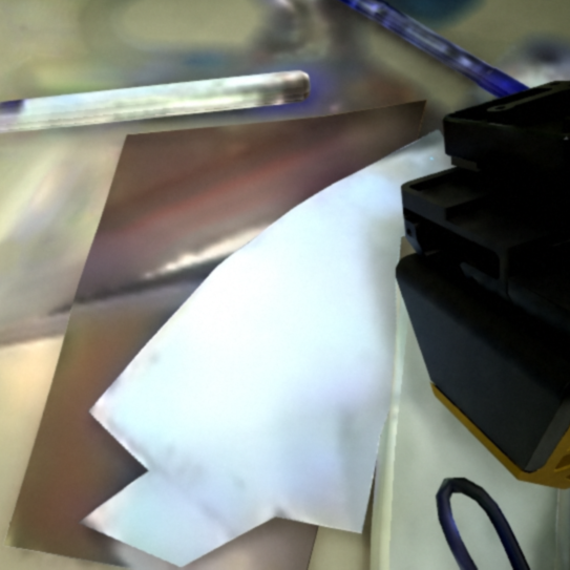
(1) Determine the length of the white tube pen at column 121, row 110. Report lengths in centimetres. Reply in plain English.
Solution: A ruler laid along the white tube pen at column 121, row 110 would read about 11.2 cm.
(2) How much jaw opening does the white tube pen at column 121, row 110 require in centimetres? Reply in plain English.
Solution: Edge to edge, the white tube pen at column 121, row 110 spans 1.4 cm.
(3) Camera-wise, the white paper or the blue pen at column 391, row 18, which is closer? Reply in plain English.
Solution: In the comparison between the white paper and the blue pen at column 391, row 18, the closer to the camera is the white paper.
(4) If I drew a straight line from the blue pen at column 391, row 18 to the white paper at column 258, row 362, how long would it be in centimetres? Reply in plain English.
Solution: The white paper at column 258, row 362 lies at a distance from the blue pen at column 391, row 18 of about 17.6 cm.
